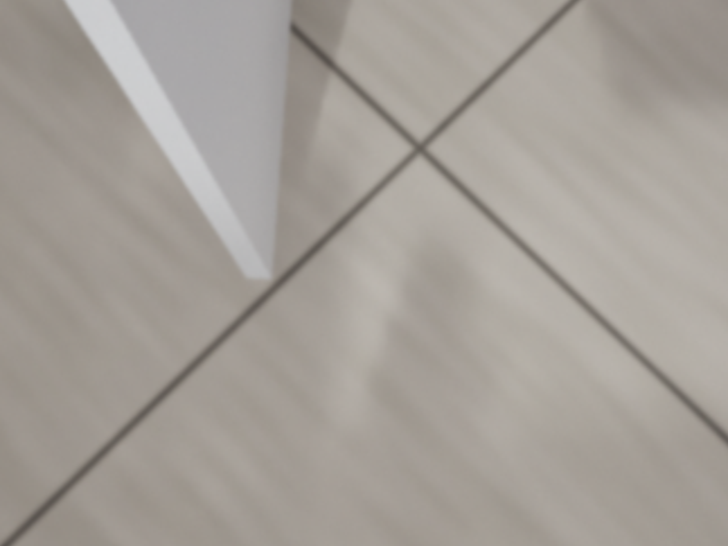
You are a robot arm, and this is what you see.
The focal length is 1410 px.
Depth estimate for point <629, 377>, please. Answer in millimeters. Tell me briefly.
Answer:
Close to 991 millimetres.
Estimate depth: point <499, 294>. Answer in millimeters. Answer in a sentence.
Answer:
It's roughly 1010 millimetres from the lens.
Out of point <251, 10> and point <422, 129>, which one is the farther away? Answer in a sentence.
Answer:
Point <422, 129> is farther.
